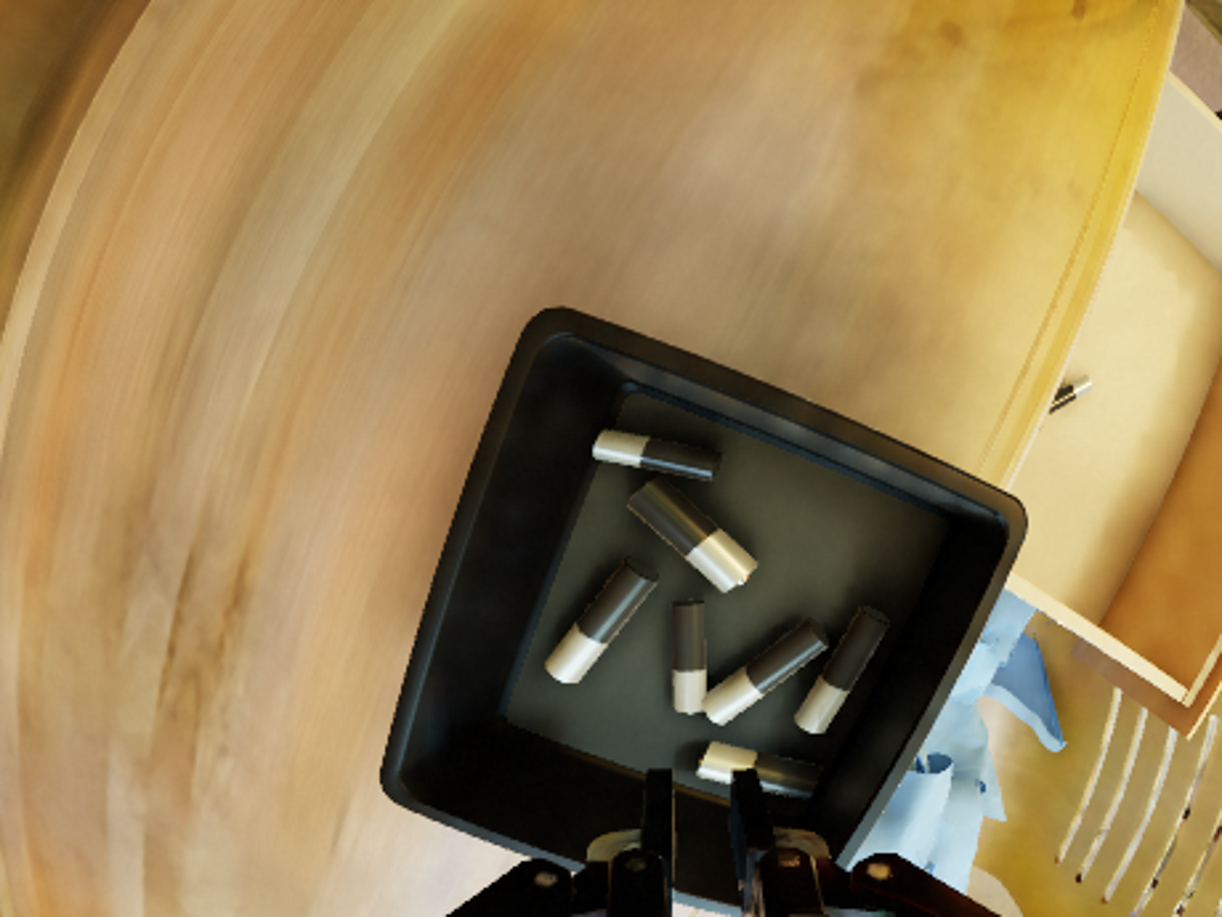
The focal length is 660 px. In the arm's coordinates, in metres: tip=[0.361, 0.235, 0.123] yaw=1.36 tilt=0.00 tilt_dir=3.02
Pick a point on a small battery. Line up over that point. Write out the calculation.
Small battery: at (689, 623)
Where the gripper would land: (693, 699)
Error right in the picture ≈ -0.002 m
Error up in the picture ≈ 0.029 m
Picture right, in the arm's axes = (cos(yaw), sin(yaw)) = (cos(1.36), sin(1.36)) = (0.209, 0.978)
Picture up, in the arm's axes = (-sin(yaw), cos(yaw)) = (-0.978, 0.209)
Move = error right × picture right + error up × picture up = -0.002 × (0.209, 0.978) + 0.029 × (-0.978, 0.209) = (-0.029, 0.004) m
Target = tip + move = (0.361, 0.235) + (-0.029, 0.004) = (0.332, 0.239) m
Distance to move = √((-0.029)² + 0.004²) = 0.029 m
Lined up before moving (within 0.02 m)? 0.029 ≥ 0.02, so no
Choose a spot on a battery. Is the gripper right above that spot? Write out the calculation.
Battery: at (599, 615)
Where the gripper would land: (693, 699)
Error right in the picture ≈ -0.033 m
Error up in the picture ≈ 0.034 m
Picture right, in the arm's axes = (cos(yaw), sin(yaw)) = (cos(1.36), sin(1.36)) = (0.209, 0.978)
Picture up, in the arm's axes = (-sin(yaw), cos(yaw)) = (-0.978, 0.209)
Move = error right × picture right + error up × picture up = -0.033 × (0.209, 0.978) + 0.034 × (-0.978, 0.209) = (-0.040, -0.025) m
Target = tip + move = (0.361, 0.235) + (-0.040, -0.025) = (0.321, 0.210) m
Distance to move = √((-0.040)² + (-0.025)²) = 0.047 m
Lined up (within 0.02 m)? 0.047 ≥ 0.02, so no
